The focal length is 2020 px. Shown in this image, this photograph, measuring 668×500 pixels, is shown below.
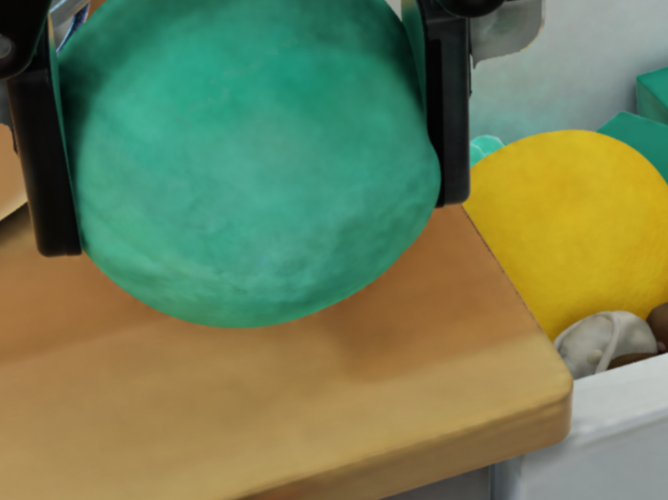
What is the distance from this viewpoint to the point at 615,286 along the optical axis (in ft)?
1.465

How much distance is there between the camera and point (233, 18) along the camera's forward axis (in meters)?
0.301

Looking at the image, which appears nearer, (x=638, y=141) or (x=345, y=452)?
(x=345, y=452)

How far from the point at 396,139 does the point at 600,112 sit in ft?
0.815

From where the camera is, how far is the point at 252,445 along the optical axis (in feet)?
1.137

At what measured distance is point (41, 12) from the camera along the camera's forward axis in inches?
11.31

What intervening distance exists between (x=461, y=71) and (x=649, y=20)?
0.235 m

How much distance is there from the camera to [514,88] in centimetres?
53.0

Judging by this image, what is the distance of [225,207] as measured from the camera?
297 mm

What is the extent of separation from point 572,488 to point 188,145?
0.383 ft

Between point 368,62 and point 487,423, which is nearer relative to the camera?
point 368,62

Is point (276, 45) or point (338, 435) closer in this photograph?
point (276, 45)

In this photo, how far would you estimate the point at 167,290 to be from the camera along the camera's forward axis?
1.023ft

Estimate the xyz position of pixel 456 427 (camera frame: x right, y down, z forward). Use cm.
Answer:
(2.1, 3.1, 34.8)

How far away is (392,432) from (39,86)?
92mm

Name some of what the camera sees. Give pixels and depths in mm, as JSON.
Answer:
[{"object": "green plush toy", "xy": [177, 123], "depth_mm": 297}]

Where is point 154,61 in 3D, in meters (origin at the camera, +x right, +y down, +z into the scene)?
(-0.027, -0.028, 0.301)

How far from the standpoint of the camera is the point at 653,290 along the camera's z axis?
0.452 meters
